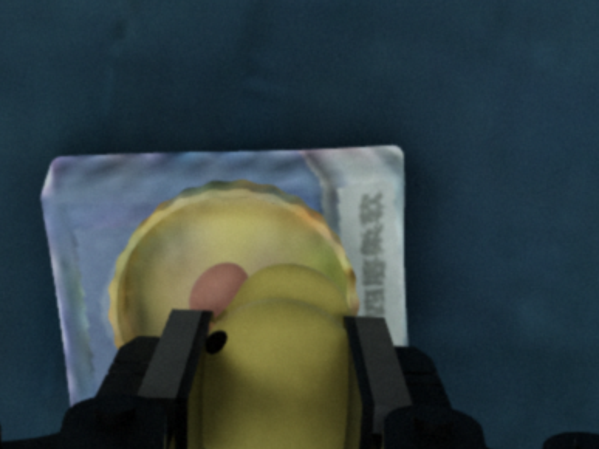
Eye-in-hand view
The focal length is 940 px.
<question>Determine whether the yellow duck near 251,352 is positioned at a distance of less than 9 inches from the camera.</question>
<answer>yes</answer>
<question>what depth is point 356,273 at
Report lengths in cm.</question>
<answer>18.8 centimetres</answer>
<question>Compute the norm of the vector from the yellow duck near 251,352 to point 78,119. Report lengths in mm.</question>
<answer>87 millimetres</answer>
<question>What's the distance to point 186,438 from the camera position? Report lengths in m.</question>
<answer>0.121 metres</answer>
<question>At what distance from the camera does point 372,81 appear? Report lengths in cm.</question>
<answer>20.2 centimetres</answer>
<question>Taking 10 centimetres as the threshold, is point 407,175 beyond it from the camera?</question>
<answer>yes</answer>
